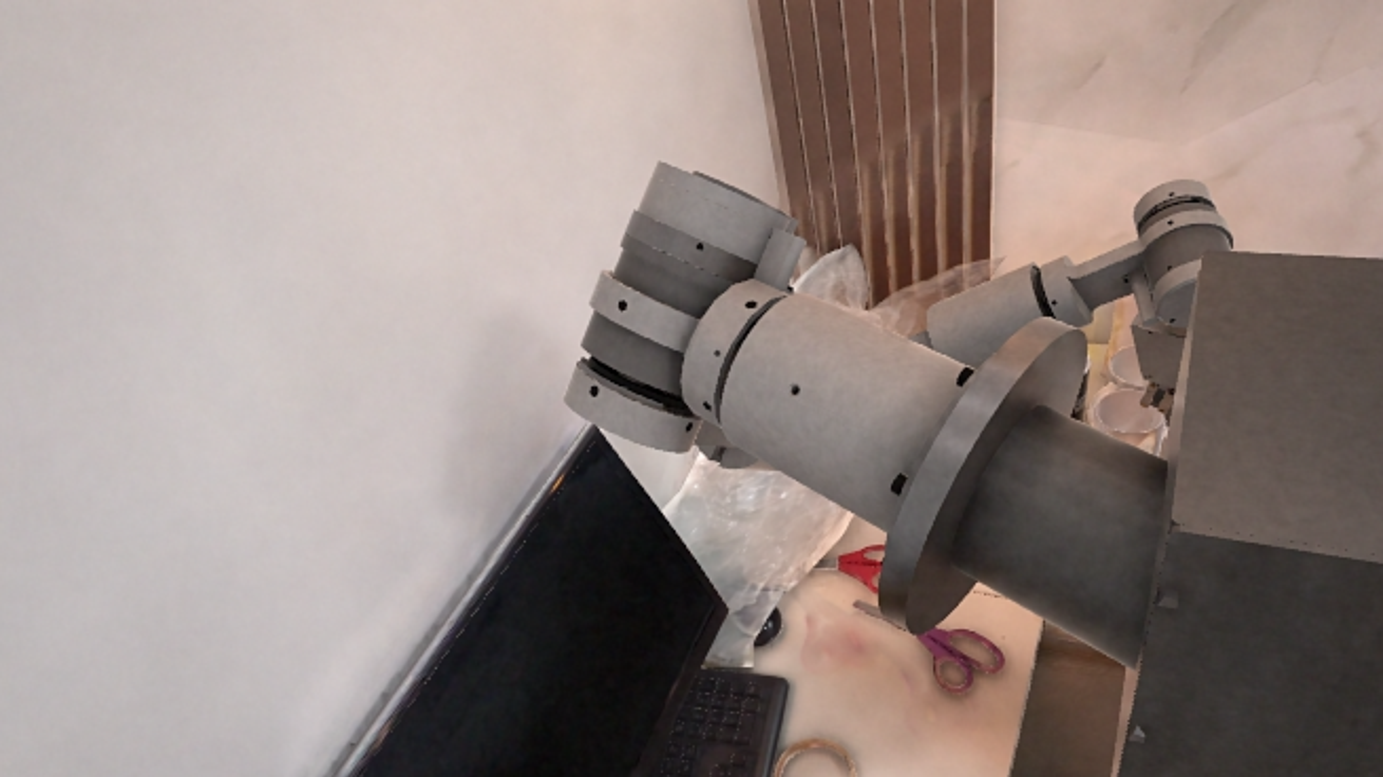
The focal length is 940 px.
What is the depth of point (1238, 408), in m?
0.34
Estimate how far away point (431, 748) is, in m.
0.75
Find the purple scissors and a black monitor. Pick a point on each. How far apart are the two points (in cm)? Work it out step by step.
Purple scissors: at (934, 640), depth ≈ 106.2 cm
Black monitor: at (522, 718), depth ≈ 82.3 cm
Difference across the image ≈ 41.7 cm
Depth difference = 106.2 - 82.3 = 23.9 cm
Distance = √(difference across the image² + depth difference²) = √(41.7² + 23.9²) = 48.1 cm
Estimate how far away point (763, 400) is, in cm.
47.8
